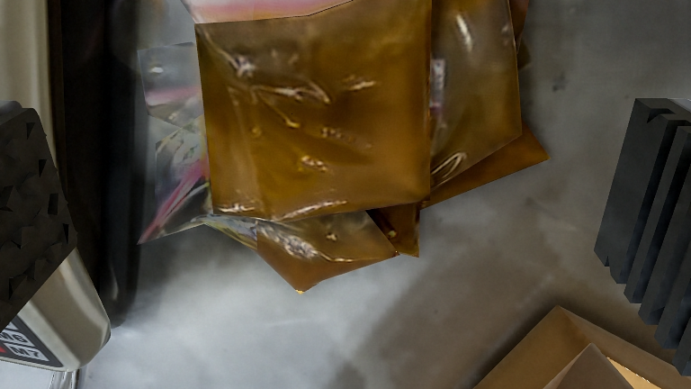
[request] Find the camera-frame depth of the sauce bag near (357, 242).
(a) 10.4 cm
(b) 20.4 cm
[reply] (b) 20.4 cm
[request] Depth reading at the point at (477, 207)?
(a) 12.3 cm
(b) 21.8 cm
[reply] (b) 21.8 cm
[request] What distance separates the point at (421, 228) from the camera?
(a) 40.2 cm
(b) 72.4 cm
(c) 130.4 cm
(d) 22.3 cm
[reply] (d) 22.3 cm
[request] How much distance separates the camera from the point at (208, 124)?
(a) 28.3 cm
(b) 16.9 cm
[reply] (b) 16.9 cm
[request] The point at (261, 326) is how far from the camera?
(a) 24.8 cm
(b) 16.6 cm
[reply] (a) 24.8 cm
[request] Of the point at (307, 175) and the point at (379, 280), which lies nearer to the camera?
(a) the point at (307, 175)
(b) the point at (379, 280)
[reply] (a) the point at (307, 175)
